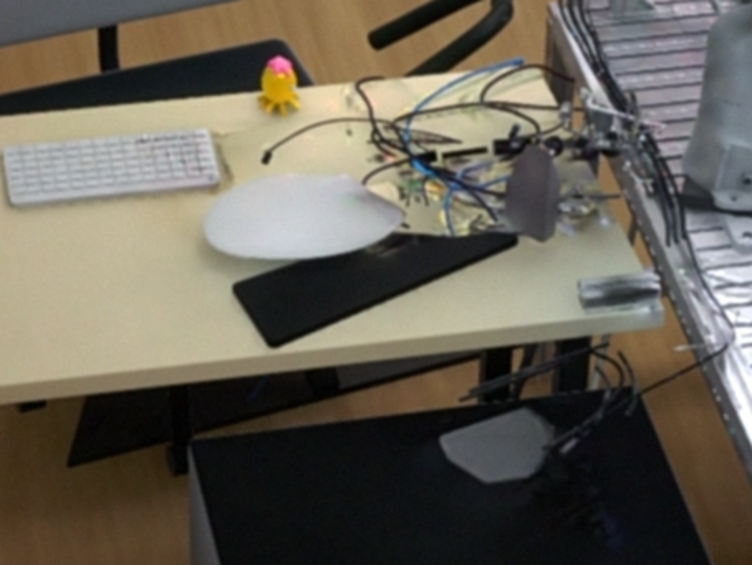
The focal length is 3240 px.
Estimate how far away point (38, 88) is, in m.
4.94
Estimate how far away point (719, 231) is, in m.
4.27
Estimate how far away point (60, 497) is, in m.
4.90
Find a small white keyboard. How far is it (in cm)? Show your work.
Pixel: (55, 161)
Opposite edges: (5, 178), (215, 157)
Span in pixels = sqrt((215 - 5)^2 + (178 - 157)^2) = 211 px
Actual span: about 28.0 cm
Distance from the camera = focal length * actual span / span in pixels = 3240 * 28.0 / 211 = 430.0 cm
